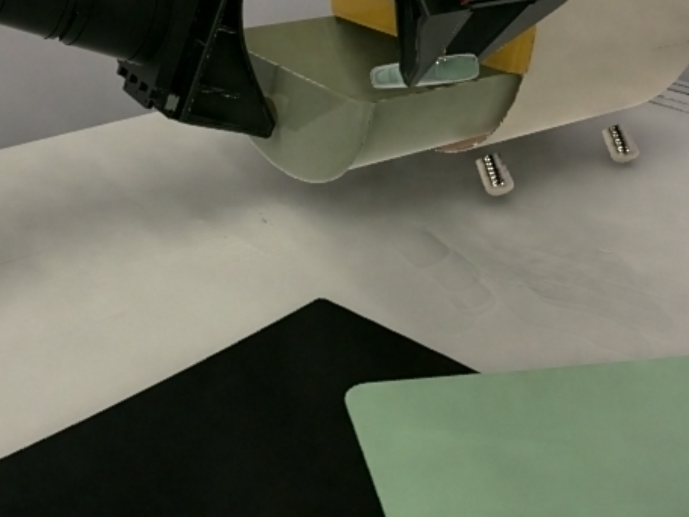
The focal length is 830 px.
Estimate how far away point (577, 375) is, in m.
0.393
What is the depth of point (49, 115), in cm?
82.5
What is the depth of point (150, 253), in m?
0.542
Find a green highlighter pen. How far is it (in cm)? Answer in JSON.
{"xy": [455, 65], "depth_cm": 40.3}
